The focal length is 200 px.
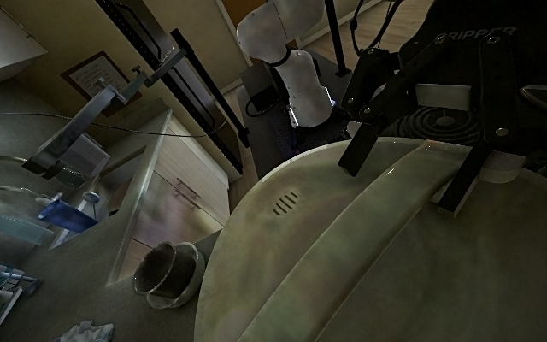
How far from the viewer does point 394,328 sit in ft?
0.372

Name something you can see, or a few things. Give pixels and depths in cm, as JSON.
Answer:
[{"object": "blue cup", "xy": [62, 213], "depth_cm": 82.9}]

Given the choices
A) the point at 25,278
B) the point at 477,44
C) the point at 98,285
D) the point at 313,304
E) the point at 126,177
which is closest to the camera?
the point at 313,304

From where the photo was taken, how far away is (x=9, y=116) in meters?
1.118

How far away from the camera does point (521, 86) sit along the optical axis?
117 millimetres

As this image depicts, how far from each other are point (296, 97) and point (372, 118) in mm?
592

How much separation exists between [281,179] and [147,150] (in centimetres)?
119.8

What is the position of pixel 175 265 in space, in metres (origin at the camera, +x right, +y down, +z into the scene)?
(-0.197, 0.190, 0.412)

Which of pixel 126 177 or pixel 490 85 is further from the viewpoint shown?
pixel 126 177

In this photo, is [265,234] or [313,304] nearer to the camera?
[313,304]

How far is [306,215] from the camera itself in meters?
0.172

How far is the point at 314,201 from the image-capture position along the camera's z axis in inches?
6.94

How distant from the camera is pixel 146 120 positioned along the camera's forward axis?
5.082 ft

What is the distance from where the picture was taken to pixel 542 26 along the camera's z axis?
0.354ft

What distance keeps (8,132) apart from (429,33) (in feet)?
5.827

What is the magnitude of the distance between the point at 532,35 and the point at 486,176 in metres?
0.079

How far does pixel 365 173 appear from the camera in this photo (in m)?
0.173

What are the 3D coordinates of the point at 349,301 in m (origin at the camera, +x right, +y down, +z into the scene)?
(0.048, 0.083, 0.130)
